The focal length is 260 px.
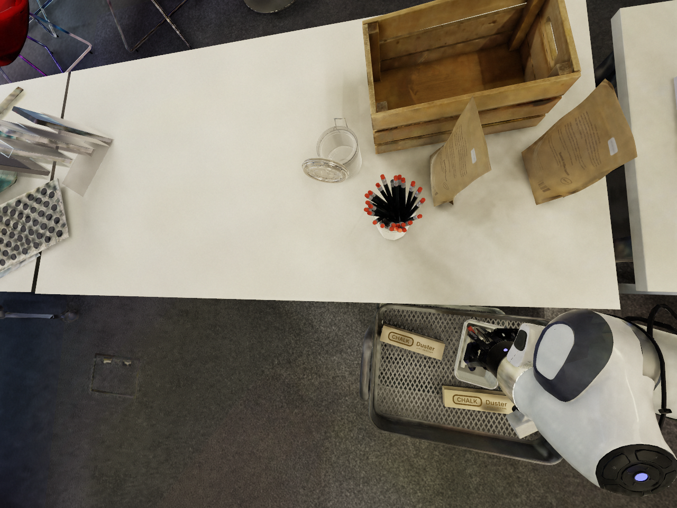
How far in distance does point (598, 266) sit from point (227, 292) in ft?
2.705

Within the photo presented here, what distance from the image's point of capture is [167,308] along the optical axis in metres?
1.532

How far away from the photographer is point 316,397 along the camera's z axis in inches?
51.40

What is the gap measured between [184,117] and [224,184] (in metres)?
0.260

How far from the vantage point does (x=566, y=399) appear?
29.6 centimetres

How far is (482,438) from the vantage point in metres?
0.584

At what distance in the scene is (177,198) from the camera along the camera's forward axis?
73.0 centimetres

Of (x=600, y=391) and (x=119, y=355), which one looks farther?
(x=119, y=355)

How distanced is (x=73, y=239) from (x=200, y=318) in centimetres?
81.2

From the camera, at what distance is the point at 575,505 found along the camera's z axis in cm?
105.6

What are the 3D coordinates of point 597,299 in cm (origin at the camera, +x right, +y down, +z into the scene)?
(51.1, 9.0, 51.0)

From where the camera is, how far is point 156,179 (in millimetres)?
752

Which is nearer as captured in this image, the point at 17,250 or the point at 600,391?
the point at 600,391

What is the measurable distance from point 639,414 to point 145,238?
0.994 metres

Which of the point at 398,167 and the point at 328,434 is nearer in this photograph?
the point at 398,167

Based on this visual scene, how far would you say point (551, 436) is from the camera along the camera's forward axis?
30.5cm

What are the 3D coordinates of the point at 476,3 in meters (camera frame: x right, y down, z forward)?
(0.271, -0.492, 0.507)
